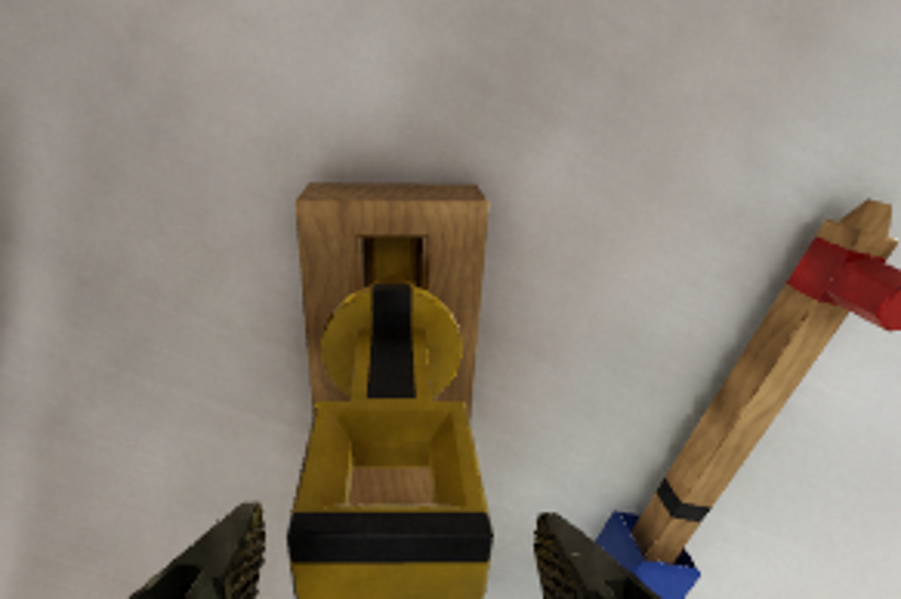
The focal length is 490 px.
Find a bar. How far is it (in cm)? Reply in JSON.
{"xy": [689, 486], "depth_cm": 22.0}
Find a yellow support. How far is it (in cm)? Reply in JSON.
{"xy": [393, 331], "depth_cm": 14.8}
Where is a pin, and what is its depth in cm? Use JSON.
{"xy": [865, 294], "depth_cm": 16.2}
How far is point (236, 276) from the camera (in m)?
0.200
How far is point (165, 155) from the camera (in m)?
0.179
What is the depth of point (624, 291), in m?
0.204
